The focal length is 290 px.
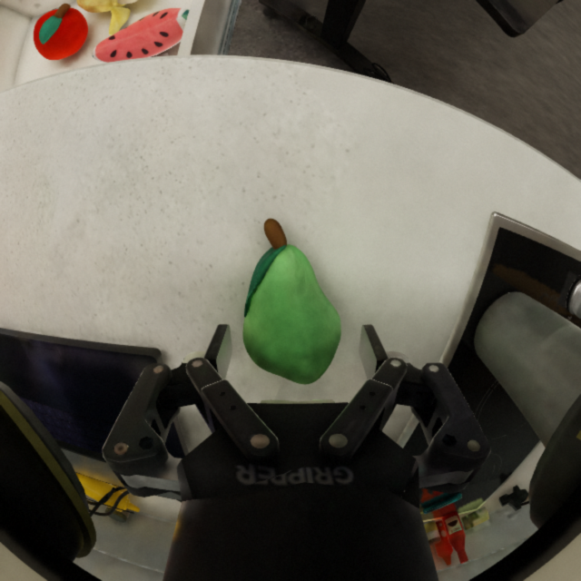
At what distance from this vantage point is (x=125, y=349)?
0.709ft

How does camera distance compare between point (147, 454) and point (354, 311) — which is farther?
point (354, 311)

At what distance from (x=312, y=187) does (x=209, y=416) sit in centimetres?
14.7

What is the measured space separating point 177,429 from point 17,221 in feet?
0.827

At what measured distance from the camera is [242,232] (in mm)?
193

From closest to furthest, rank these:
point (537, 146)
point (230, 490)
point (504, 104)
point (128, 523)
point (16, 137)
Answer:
point (230, 490) < point (16, 137) < point (128, 523) < point (504, 104) < point (537, 146)

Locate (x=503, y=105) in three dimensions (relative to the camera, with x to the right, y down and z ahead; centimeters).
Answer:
(91.6, -79.5, 84.4)

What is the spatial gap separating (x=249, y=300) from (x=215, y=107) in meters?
0.128

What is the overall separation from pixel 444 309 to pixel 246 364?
168 millimetres

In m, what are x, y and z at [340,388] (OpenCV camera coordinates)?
(0.044, 0.086, 0.243)

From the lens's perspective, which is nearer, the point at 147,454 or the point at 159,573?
the point at 147,454

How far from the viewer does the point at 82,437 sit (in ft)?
0.847

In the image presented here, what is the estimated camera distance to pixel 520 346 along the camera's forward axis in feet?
0.519

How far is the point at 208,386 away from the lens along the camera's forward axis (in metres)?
0.109

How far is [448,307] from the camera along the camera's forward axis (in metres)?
0.215

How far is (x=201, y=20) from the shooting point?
0.183 metres

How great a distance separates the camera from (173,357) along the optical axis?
0.755 ft
